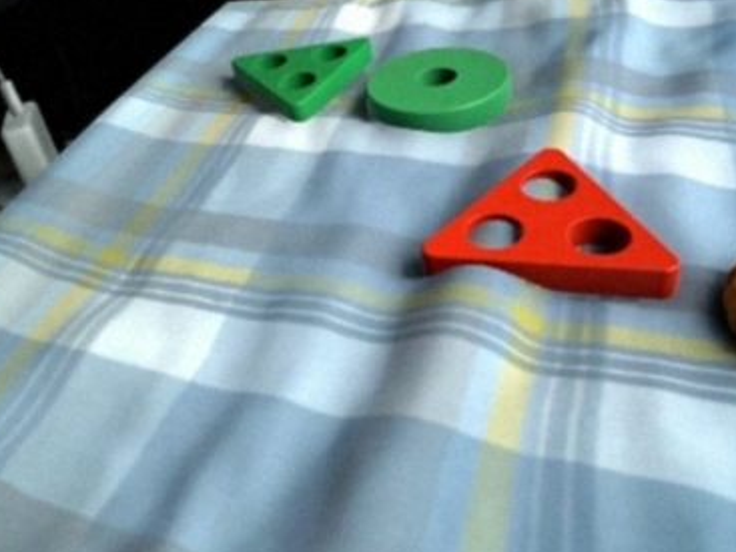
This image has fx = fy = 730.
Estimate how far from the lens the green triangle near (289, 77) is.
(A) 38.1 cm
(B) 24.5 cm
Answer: (B) 24.5 cm
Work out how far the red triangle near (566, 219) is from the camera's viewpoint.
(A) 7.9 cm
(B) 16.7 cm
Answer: (B) 16.7 cm
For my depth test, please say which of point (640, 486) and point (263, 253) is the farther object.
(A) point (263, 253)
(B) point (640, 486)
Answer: (A) point (263, 253)
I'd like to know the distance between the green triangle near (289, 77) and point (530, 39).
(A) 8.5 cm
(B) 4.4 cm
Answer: (A) 8.5 cm
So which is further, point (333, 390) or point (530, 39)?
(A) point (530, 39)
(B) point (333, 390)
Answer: (A) point (530, 39)
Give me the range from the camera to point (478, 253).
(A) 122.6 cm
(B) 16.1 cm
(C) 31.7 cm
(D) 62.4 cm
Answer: (B) 16.1 cm
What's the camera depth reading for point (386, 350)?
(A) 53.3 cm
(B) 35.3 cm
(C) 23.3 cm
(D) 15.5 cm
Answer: (D) 15.5 cm
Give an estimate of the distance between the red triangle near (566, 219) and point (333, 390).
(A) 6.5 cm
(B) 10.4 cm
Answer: (A) 6.5 cm
